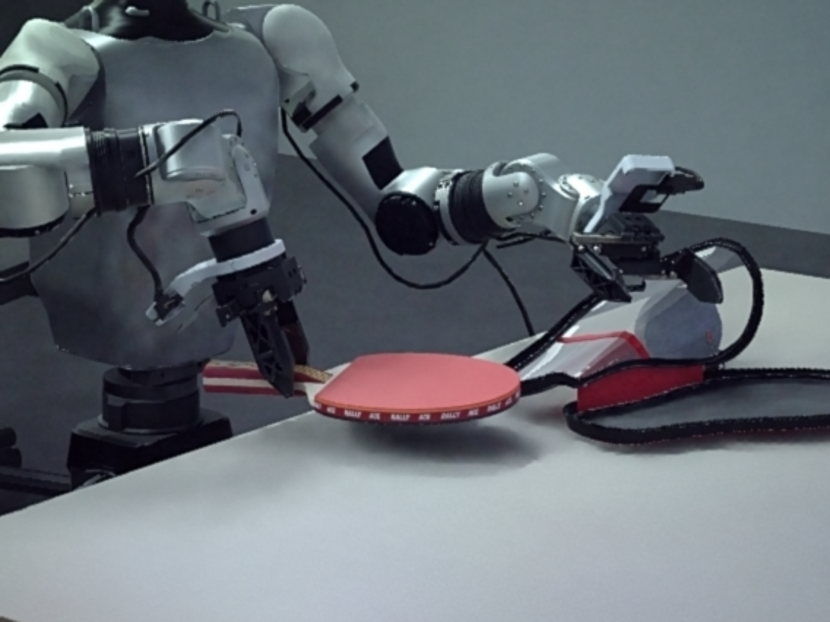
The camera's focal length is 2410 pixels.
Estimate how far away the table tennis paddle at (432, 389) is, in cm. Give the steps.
Physical size ≈ 18.1 cm
Opposite edges: (294, 389), (519, 389)
Size in pixels = 519 - 294 = 225 px
Distance from the camera = focal length · physical size / size in pixels = 2410 · 18.1 / 225 = 193.9 cm
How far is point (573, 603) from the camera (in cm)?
153.3
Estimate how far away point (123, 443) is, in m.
2.120
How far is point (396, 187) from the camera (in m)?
2.188
